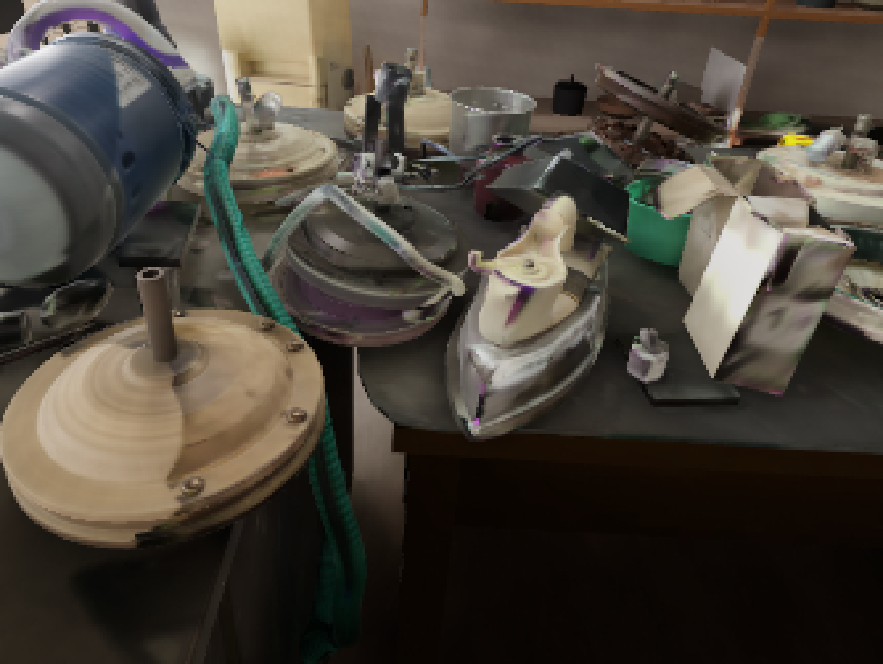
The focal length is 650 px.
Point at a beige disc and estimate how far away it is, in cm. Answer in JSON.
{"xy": [204, 445], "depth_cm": 35.0}
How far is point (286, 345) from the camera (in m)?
0.443
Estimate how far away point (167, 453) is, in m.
0.343
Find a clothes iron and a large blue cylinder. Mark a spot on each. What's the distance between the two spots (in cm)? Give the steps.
Clothes iron: at (506, 355), depth ≈ 46.1 cm
Large blue cylinder: at (77, 226), depth ≈ 45.6 cm
Difference across the image ≈ 31.6 cm
Depth difference = 46.1 - 45.6 = 0.5 cm
Straight-line distance = √(difference across the image² + depth difference²) = √(31.6² + 0.5²) = 31.6 cm
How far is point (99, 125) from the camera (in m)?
0.474
